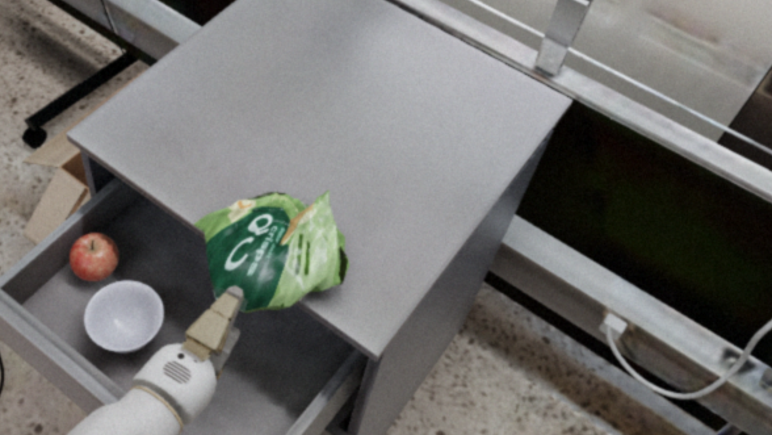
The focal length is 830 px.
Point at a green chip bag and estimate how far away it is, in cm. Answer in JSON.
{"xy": [288, 243], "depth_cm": 112.9}
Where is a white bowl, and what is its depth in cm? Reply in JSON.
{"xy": [108, 314], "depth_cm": 134.1}
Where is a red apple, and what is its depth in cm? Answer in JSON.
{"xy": [96, 264], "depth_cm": 135.2}
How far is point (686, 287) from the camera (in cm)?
155.3
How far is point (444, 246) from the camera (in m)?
1.217
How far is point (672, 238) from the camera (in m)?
1.500
